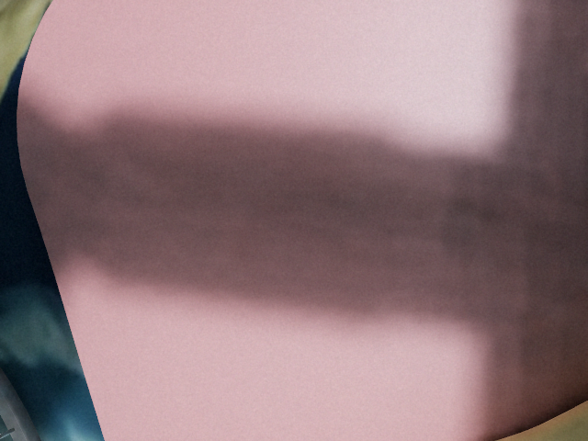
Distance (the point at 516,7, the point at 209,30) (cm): 8.0
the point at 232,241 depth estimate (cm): 18.6
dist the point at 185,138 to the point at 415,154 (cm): 6.5
